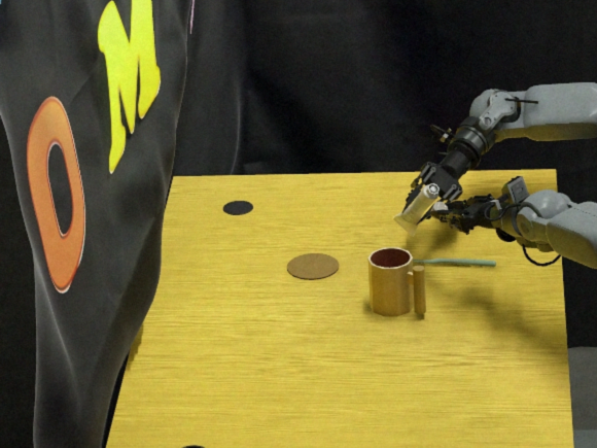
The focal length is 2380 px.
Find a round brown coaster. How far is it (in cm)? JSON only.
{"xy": [323, 270], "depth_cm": 458.3}
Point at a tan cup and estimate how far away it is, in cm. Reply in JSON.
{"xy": [407, 287], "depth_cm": 440.5}
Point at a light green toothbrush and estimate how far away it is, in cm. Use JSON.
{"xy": [435, 261], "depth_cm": 458.4}
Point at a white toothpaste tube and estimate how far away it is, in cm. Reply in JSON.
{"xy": [424, 200], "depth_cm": 448.2}
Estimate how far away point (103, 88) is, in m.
4.159
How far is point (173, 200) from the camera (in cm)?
487.9
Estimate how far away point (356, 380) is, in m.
4.229
